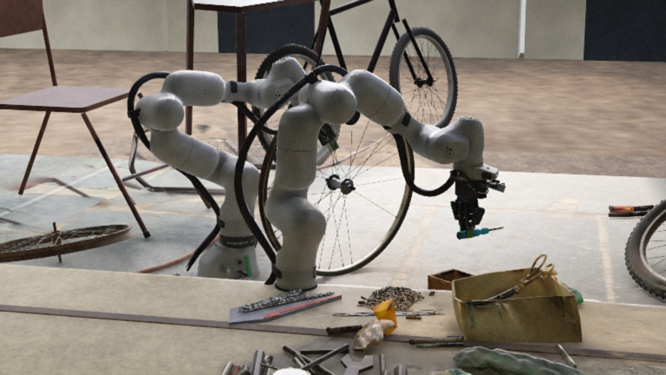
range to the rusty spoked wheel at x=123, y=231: 3.56 m.
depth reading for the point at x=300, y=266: 2.93 m.
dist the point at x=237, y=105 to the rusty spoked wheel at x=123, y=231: 0.56 m.
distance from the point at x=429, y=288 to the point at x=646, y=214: 0.90 m.
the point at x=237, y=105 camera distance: 3.55 m.
